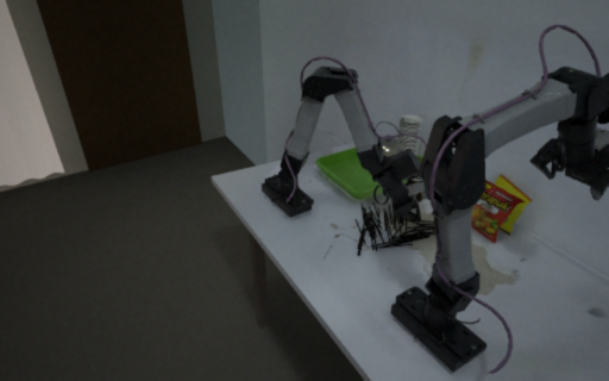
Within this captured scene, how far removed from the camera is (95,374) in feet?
5.474

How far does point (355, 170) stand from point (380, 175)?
359 mm

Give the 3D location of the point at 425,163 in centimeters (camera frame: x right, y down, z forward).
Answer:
(20.2, -4.5, 70.8)

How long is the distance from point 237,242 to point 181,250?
0.303m

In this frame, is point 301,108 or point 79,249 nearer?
point 301,108

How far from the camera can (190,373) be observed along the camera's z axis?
5.491 ft

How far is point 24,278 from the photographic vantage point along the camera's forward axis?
2122 mm

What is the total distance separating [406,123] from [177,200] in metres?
1.792

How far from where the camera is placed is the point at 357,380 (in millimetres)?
1649

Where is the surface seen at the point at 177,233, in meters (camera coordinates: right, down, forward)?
(-0.727, 0.249, 2.426)

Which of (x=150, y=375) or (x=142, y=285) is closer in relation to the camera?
(x=150, y=375)

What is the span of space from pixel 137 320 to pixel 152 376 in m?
0.316

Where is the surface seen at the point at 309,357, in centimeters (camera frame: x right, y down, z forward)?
(2.2, 68.6, 173.4)

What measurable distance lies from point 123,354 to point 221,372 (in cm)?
43.0

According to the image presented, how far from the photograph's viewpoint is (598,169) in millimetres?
756

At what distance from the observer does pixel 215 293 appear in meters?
2.035

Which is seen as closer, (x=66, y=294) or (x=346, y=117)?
(x=346, y=117)

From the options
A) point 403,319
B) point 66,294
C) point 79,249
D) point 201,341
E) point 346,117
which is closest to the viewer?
point 403,319

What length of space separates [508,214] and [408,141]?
0.389 m

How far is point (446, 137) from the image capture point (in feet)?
2.196

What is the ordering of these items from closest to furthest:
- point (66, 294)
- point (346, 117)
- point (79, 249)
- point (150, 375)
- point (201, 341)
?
point (346, 117) < point (150, 375) < point (201, 341) < point (66, 294) < point (79, 249)

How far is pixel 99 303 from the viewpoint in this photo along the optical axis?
1983 mm

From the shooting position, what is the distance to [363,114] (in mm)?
1115
